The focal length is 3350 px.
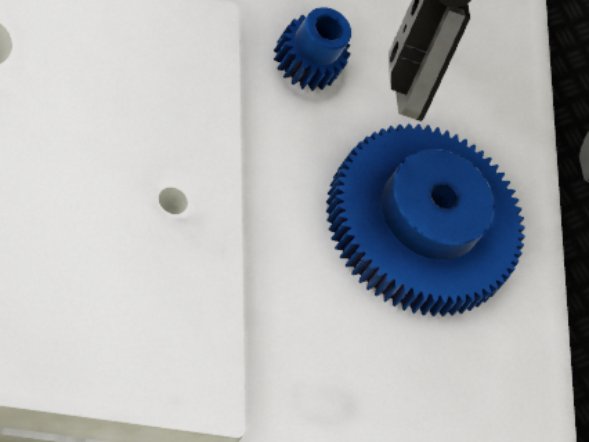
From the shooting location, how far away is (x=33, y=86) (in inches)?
39.40

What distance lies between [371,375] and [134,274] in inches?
3.20

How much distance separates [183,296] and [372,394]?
6.8 centimetres

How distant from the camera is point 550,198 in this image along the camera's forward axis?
1065mm

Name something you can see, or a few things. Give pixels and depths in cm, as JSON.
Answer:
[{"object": "large blue gear", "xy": [444, 203], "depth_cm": 103.5}, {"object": "small blue gear", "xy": [326, 28], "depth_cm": 104.8}]

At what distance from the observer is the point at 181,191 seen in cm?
100.2

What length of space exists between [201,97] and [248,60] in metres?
0.035

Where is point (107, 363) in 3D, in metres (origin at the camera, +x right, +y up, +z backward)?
(-0.054, -0.041, -0.965)

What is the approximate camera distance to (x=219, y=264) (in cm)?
99.4

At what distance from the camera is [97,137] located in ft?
3.281

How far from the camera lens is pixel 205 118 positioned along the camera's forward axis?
1.017m

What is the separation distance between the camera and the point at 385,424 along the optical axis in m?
1.003

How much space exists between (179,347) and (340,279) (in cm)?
7.0

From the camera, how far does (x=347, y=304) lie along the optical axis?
101.9 cm

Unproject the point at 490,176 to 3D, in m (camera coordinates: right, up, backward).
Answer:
(0.061, 0.014, -1.048)
